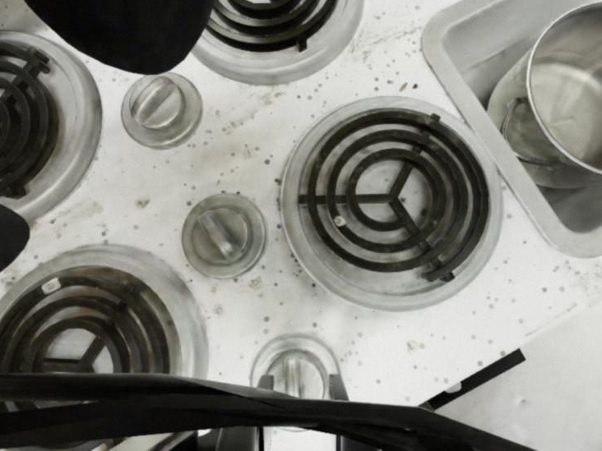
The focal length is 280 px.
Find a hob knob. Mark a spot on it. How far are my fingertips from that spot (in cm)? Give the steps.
Where the fingertips would meet: at (302, 393), depth ≈ 13.9 cm
Hob knob: at (229, 230), depth ≈ 16.7 cm
Forward = object depth - fingertip depth = 16.7 - 13.9 = 2.8 cm
Right of the fingertips ≈ -4.3 cm
Down from the fingertips ≈ -7.9 cm
Total distance = √(forward² + right² + down²) = √(2.8² + (-4.3)² + (-7.9)²) = 9.4 cm
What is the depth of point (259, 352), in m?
0.17
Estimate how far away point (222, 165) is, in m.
0.18
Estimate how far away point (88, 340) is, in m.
0.17
